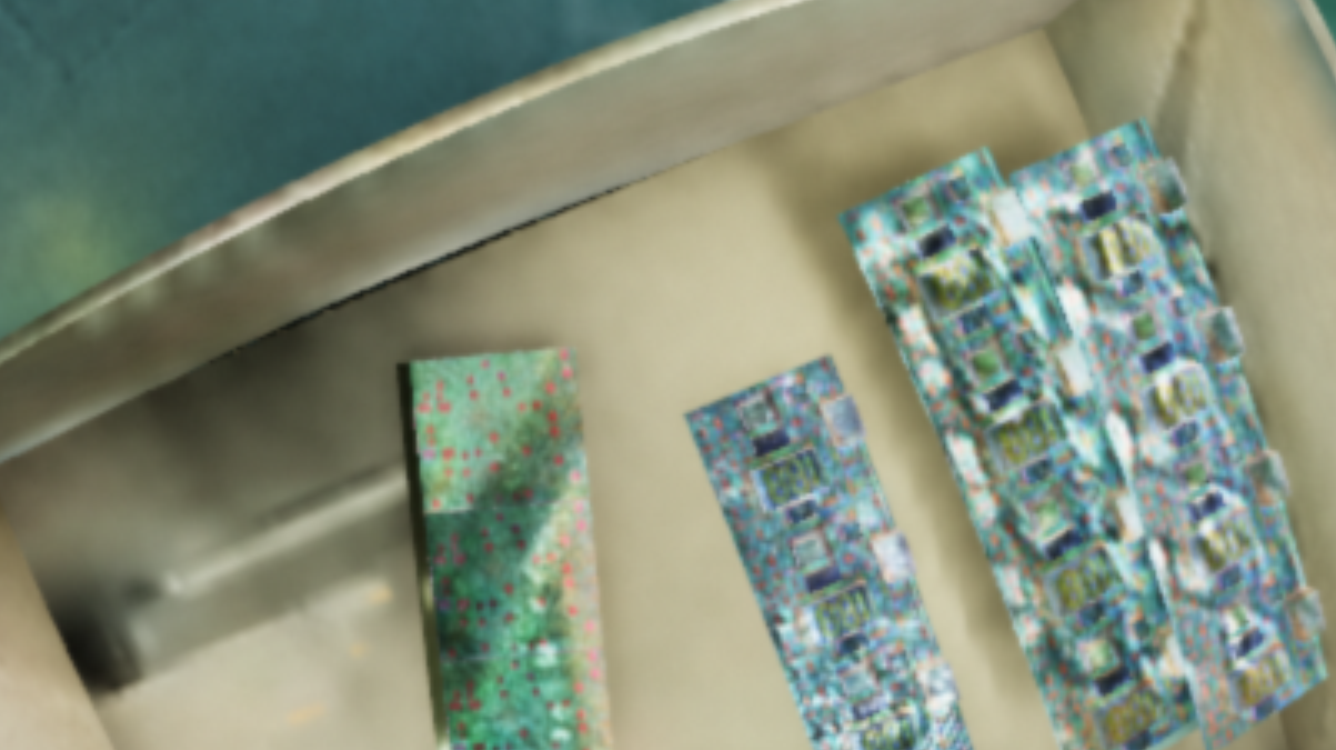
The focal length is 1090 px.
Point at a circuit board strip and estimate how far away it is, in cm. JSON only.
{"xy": [481, 618], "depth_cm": 20.0}
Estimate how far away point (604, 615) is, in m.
0.204
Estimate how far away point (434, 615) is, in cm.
20.2
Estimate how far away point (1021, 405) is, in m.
0.175
